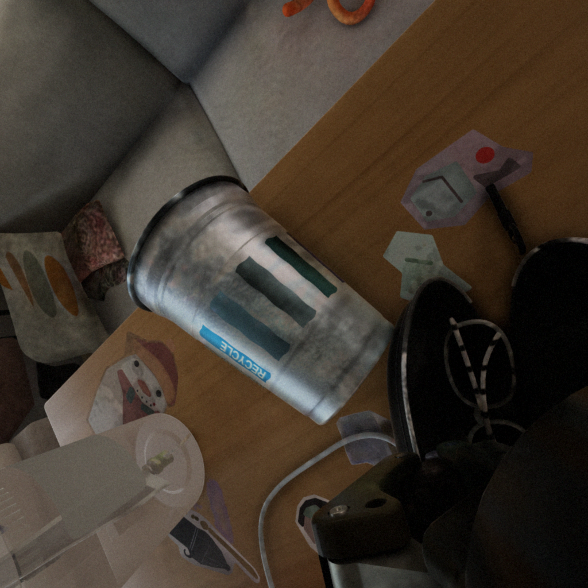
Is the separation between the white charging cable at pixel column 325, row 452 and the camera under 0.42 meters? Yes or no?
yes
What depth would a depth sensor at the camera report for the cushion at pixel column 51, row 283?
It's roughly 0.979 meters from the lens.
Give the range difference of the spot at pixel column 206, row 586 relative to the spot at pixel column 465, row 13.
0.090 meters behind.
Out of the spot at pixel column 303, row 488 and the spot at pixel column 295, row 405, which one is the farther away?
The more distant is the spot at pixel column 303, row 488.
